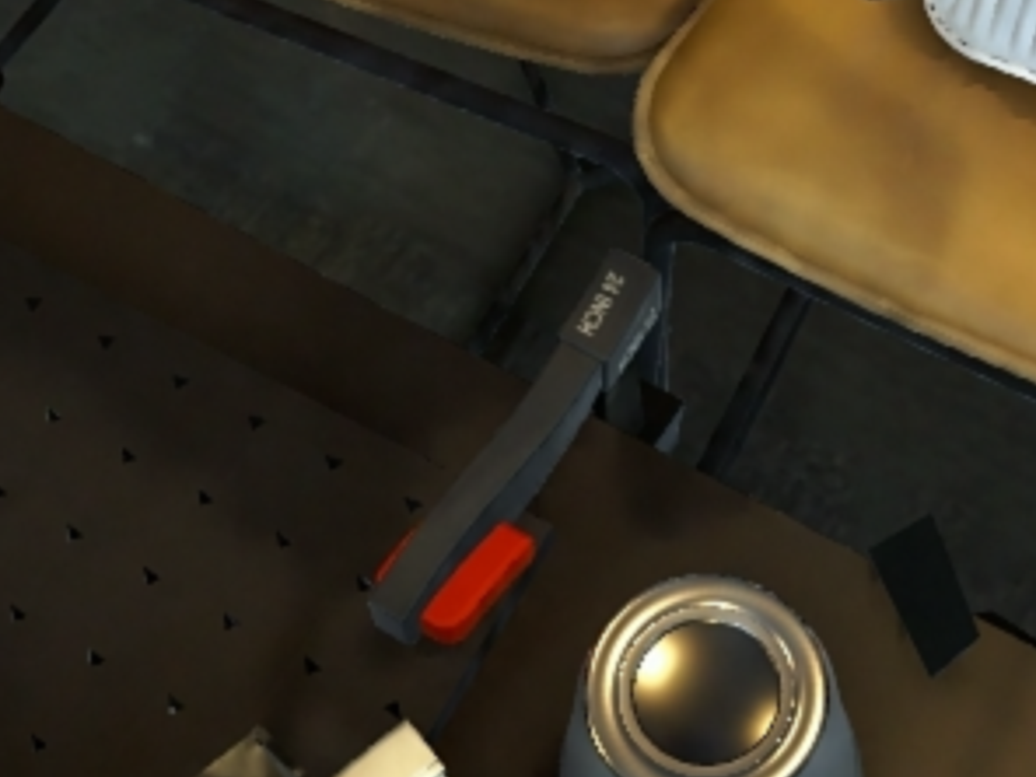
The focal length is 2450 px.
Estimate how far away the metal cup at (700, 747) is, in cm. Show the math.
Real size ≈ 7.2 cm
Edge pixels: (564, 747), (857, 747)
Size in pixels = 857 − 564 = 293 px
Depth = focal length × real size / size in pixels = 2450 × 7.2 / 293 = 60.2 cm
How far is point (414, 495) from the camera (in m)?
0.654
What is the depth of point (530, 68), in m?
1.581
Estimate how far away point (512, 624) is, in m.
0.645
